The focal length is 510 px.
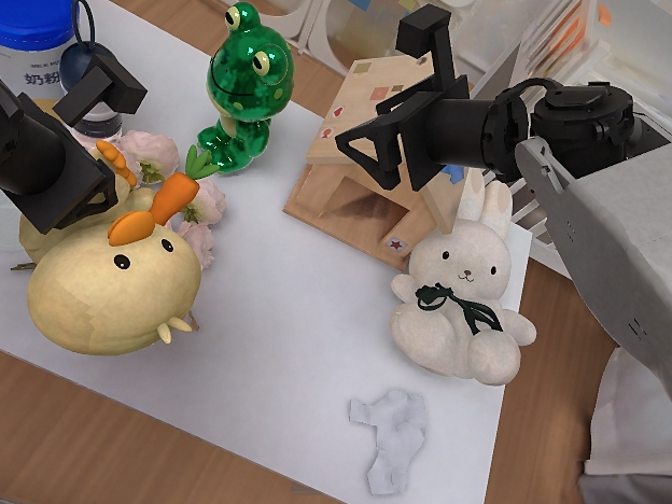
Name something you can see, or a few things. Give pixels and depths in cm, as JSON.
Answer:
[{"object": "crumpled white wipe", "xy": [395, 430], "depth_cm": 75.9}, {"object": "pink flower", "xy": [144, 144], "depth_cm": 73.1}, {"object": "yellow plush toy", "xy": [119, 303], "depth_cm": 42.6}, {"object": "white rabbit plush toy", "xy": [452, 273], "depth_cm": 76.9}]

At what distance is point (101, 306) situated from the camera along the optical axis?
0.419 meters

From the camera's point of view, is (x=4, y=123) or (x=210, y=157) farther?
(x=210, y=157)

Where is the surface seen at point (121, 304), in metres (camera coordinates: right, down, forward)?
(-0.179, 0.043, 0.427)

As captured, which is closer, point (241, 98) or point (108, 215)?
point (108, 215)

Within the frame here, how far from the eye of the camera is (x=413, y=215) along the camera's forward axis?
2.539ft

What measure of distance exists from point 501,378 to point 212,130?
0.577m

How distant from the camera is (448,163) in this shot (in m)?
0.449

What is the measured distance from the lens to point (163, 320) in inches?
18.20

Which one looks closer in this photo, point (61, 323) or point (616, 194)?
point (616, 194)

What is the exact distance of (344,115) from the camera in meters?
0.756

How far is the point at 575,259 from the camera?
1.182 feet

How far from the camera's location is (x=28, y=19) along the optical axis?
62.8cm

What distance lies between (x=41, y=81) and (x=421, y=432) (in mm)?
731

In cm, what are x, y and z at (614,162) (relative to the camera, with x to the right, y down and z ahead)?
(19.9, -6.4, 36.6)

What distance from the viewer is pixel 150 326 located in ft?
1.481

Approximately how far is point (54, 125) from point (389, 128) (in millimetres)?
271

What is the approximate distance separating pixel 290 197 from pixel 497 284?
360mm
